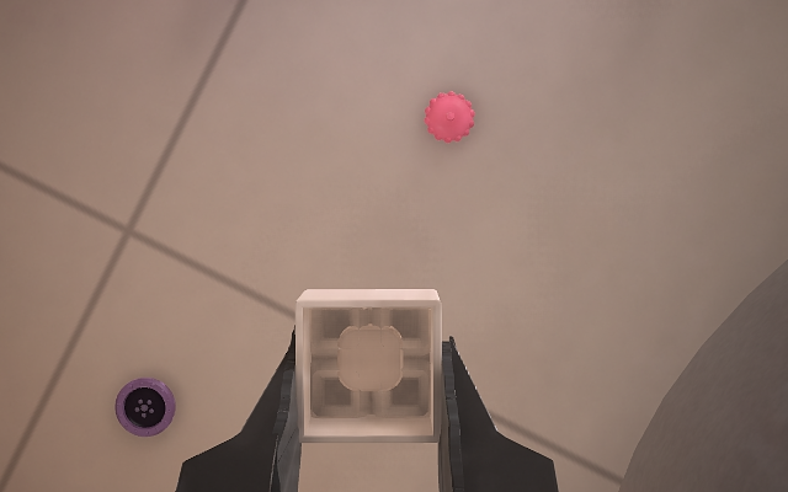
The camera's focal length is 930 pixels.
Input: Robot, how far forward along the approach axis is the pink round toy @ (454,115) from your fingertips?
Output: 12.9 inches
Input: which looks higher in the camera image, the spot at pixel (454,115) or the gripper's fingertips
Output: the spot at pixel (454,115)
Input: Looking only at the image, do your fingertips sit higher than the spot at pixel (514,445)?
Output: yes
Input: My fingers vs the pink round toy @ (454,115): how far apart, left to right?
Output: 1.4 inches to the right
